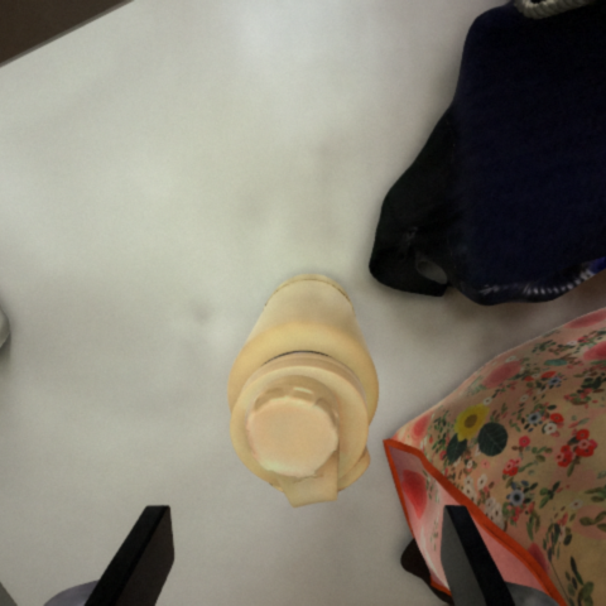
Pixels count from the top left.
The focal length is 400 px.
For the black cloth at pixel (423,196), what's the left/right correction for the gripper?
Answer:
right by 0.097 m
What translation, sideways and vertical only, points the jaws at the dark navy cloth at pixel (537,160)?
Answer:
right by 0.166 m and up by 0.139 m
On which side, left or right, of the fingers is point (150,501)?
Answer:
left
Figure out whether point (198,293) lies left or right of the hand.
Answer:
left
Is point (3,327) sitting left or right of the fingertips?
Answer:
left
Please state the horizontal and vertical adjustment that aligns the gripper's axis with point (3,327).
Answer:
left by 0.327 m and down by 0.015 m
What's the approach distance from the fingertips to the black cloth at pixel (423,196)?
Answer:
approximately 0.256 m
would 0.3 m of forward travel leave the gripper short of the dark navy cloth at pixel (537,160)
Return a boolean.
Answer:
false
